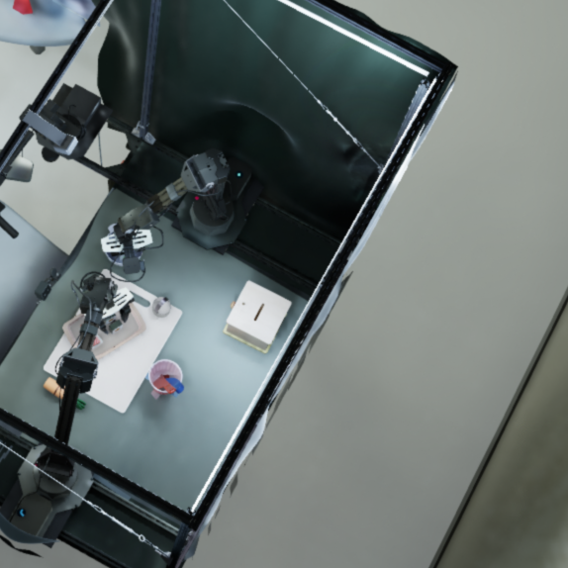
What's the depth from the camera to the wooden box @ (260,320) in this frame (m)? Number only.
4.46

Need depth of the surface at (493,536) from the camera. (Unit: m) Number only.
4.38

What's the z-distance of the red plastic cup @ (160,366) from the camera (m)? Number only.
4.43

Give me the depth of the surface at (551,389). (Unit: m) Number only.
4.77

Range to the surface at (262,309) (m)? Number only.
4.47

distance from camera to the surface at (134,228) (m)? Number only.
4.32

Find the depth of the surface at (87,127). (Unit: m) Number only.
4.67

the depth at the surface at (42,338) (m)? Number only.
4.47

